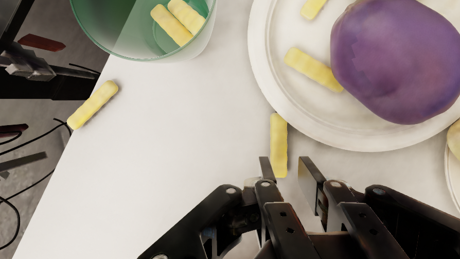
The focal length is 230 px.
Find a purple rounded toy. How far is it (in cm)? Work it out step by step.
Pixel: (421, 54)
Edge pixels: (344, 11), (454, 102)
Size in the image = √((454 − 344)² + (102 − 11)²) = 143 px
Actual size ≈ 8.3 cm
Distance = focal length × actual size / size in the image = 230 × 8.3 / 143 = 13.3 cm
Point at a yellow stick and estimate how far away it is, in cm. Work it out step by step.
Pixel: (94, 101)
Edge pixels: (70, 127), (114, 82)
Size in the image = √((114 − 70)² + (127 − 82)²) = 63 px
Actual size ≈ 5.5 cm
Distance = focal length × actual size / size in the image = 230 × 5.5 / 63 = 20.1 cm
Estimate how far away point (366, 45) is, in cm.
13.3
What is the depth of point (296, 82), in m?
0.191
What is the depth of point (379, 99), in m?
0.138
